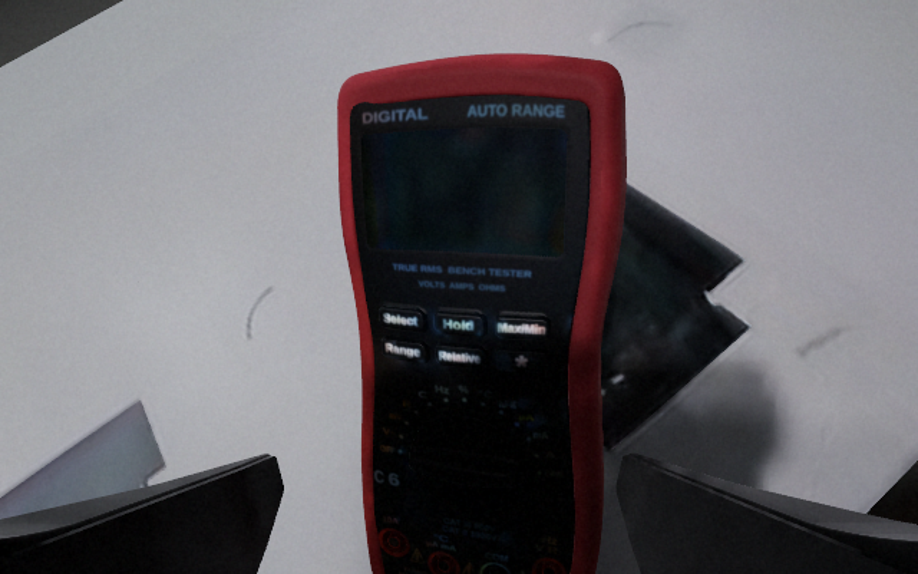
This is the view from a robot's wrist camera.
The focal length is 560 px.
the red multimeter at (451, 415) distance from fingertips ... 1.7 inches
remaining gripper advance to pixel (432, 567) ... 1.0 inches
pixel (383, 558) horizontal side vs hand ... Left
pixel (491, 436) left/right of gripper ... Right
